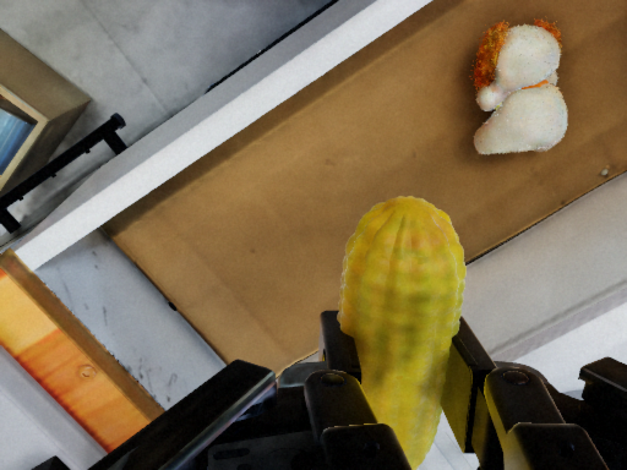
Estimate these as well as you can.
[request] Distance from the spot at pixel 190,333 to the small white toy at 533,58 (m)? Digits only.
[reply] 0.23
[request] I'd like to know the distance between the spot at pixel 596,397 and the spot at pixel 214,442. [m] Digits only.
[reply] 0.07
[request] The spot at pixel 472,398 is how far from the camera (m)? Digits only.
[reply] 0.13
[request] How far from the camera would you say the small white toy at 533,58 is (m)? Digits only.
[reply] 0.27
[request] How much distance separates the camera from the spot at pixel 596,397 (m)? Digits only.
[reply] 0.12
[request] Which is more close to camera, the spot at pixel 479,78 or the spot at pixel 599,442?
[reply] spot at pixel 599,442
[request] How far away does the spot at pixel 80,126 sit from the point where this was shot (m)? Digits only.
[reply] 0.78
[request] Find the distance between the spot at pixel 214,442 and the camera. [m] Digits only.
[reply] 0.11
